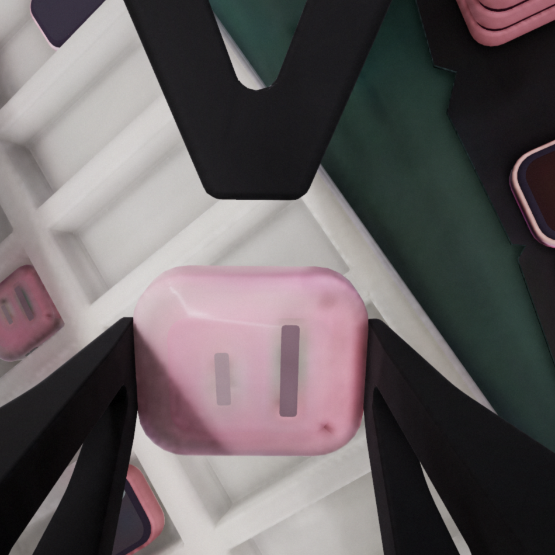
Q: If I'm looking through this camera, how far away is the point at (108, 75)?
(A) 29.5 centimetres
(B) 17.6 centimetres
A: (A)
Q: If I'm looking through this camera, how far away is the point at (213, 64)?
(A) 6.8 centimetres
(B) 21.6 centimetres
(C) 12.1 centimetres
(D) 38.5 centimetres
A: (A)
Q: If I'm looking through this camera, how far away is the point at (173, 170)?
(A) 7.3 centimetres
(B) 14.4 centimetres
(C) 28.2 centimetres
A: (C)
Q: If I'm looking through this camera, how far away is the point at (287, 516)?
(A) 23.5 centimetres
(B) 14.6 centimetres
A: (A)
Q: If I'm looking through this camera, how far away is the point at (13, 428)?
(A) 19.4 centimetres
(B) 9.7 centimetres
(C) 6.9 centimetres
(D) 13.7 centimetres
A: (C)
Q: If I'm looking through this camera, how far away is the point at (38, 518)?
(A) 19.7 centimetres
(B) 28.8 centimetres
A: (B)
